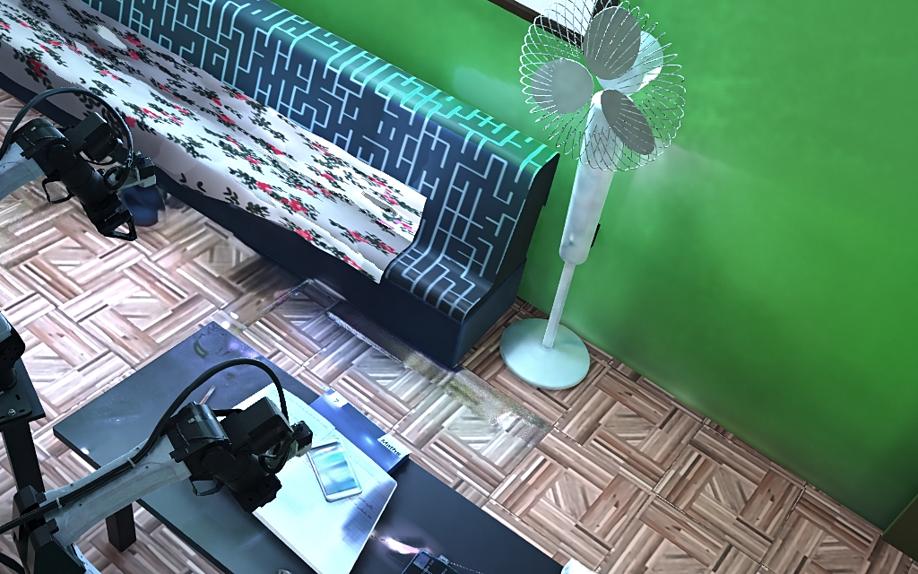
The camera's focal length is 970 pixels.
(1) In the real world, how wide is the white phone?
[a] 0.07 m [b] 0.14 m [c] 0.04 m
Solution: a
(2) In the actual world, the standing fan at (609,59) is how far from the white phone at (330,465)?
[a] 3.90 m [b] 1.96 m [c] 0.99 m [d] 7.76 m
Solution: c
